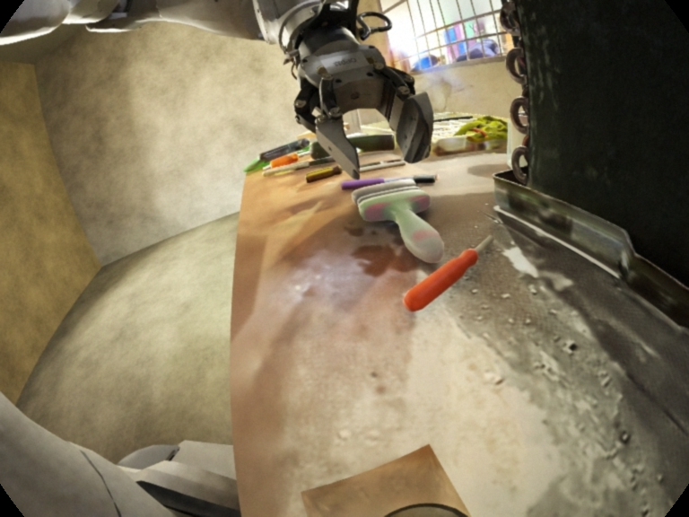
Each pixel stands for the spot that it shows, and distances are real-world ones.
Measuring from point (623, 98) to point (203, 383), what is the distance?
4.605 ft

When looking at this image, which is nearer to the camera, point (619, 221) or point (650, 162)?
point (650, 162)

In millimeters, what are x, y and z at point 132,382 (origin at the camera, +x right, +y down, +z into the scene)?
(-1095, 641, 1077)

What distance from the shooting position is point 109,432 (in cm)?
81.0

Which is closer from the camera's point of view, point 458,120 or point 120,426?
point 458,120

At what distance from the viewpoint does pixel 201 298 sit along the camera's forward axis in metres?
1.640

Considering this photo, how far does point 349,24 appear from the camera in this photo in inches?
7.95

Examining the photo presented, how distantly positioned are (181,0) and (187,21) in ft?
0.138

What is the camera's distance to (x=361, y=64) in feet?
0.634

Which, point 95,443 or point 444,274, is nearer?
point 444,274

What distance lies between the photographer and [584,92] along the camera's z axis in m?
0.128

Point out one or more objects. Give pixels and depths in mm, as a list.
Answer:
- red screwdriver (421, 294): 168 mm
- yellow-green cloth (482, 124): 504 mm
- green paint brush (407, 197): 290 mm

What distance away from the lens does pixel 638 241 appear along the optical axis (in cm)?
12.5

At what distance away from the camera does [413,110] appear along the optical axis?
0.180 m

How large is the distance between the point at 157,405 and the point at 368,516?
1.337m

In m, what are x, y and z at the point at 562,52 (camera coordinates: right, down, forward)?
(0.164, -0.154, 0.127)

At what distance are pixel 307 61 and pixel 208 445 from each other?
0.702 metres

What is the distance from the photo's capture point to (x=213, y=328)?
1370mm
